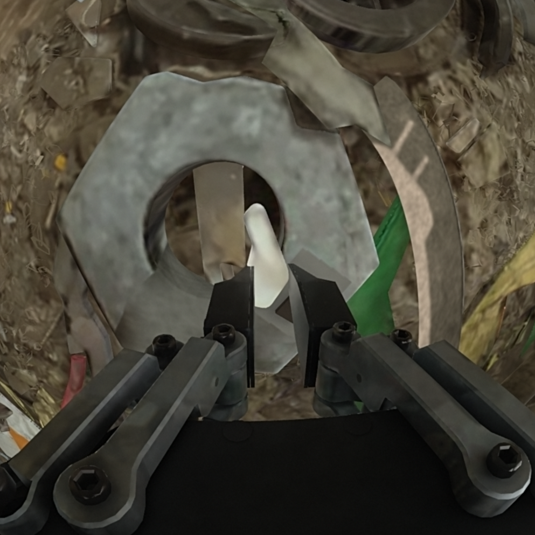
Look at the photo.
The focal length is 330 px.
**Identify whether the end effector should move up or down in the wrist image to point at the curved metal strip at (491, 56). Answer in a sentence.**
For the fingers to point right at the curved metal strip at (491, 56), the wrist-cam view says move up.

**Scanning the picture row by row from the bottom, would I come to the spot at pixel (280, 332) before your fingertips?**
Yes.

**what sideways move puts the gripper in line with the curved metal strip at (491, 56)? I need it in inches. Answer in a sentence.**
The lateral shift required before the jaws line up with the curved metal strip at (491, 56) is 5.8 inches right.

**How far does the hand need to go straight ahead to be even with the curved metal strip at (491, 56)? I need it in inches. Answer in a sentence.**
For the fingertips to be even with the curved metal strip at (491, 56), the arm must advance 2.2 inches.

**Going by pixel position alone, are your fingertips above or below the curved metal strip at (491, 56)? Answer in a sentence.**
The fingertips appear below the curved metal strip at (491, 56) in the 2D image.

